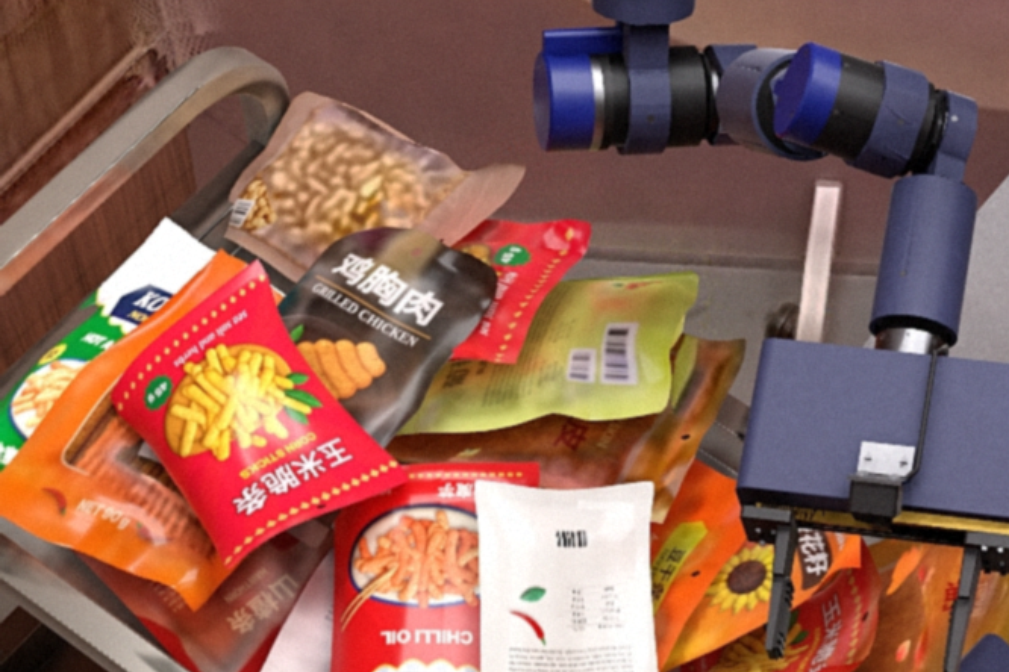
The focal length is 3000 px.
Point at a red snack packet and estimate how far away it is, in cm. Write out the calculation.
Pixel: (268, 432)
Endpoints: (172, 480), (319, 379)
Size in pixels = √((319 − 172)² + (480 − 379)²) = 178 px
Actual size ≈ 11.8 cm
Distance = focal length × actual size / size in pixels = 3000 × 11.8 / 178 = 198.9 cm
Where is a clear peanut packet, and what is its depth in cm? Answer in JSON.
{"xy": [337, 183], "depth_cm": 217.5}
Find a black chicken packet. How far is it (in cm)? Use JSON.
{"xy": [362, 283], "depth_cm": 208.2}
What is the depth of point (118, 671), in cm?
198.6
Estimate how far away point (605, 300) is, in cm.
209.8
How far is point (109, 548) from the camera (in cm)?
200.5
